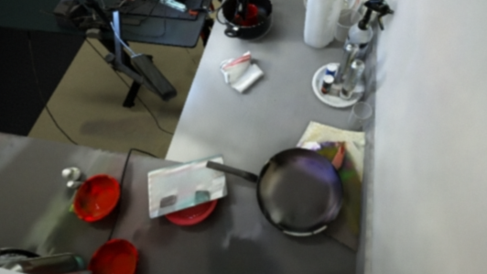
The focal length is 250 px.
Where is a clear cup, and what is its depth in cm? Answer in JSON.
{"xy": [359, 115], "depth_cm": 105.2}
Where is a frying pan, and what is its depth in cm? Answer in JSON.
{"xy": [300, 194], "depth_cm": 95.7}
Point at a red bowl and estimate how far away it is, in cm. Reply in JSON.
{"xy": [106, 193], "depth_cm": 99.5}
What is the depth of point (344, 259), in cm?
86.9
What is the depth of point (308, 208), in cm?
93.6
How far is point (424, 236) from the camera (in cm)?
50.8
